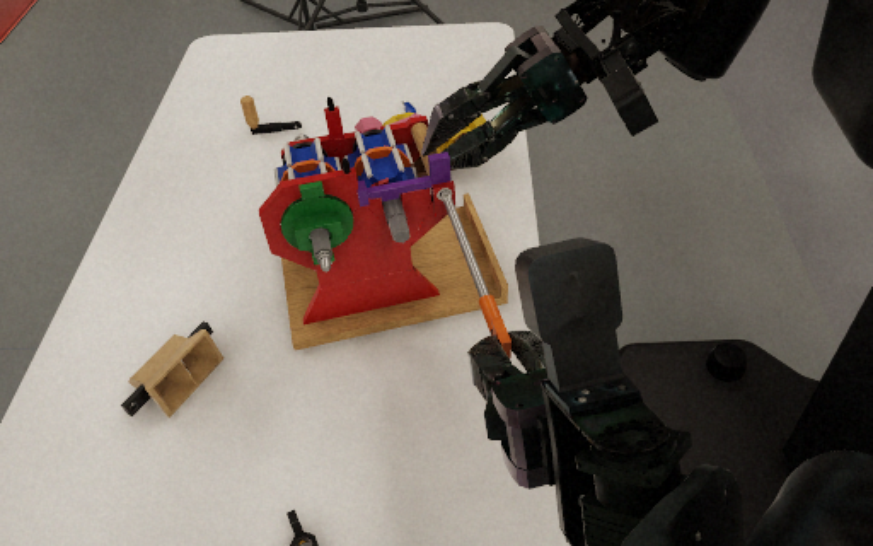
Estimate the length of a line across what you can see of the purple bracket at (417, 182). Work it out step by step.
True size ≈ 7.7 cm
Edges: (382, 201), (449, 165)
Size in the image = sqrt((449 - 382)^2 + (201 - 165)^2) = 76 px
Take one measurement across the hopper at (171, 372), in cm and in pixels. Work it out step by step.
True size ≈ 6.2 cm
Edges: (153, 354), (192, 393)
Size in the image = sqrt((192 - 153)^2 + (393 - 354)^2) = 55 px
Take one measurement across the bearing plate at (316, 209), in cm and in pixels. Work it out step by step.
True size ≈ 7.1 cm
Edges: (281, 228), (352, 218)
Size in the image = sqrt((352 - 281)^2 + (228 - 218)^2) = 72 px
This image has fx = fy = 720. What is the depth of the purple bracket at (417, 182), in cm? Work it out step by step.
Distance from the camera = focal length * true size / size in the image = 720 * 7.7 / 76 = 72.9 cm
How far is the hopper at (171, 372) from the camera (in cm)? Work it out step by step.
Distance from the camera = focal length * true size / size in the image = 720 * 6.2 / 55 = 81.2 cm
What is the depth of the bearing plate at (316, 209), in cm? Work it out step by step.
Distance from the camera = focal length * true size / size in the image = 720 * 7.1 / 72 = 71.0 cm
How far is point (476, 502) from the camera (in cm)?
68.3
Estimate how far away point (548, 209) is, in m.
2.131
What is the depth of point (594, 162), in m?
2.264
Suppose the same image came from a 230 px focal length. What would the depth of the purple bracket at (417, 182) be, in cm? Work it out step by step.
Distance from the camera = focal length * true size / size in the image = 230 * 7.7 / 76 = 23.3 cm
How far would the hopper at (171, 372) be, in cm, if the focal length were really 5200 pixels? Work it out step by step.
Distance from the camera = focal length * true size / size in the image = 5200 * 6.2 / 55 = 586.2 cm
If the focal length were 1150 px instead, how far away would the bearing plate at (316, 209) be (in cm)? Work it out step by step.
Distance from the camera = focal length * true size / size in the image = 1150 * 7.1 / 72 = 113.4 cm
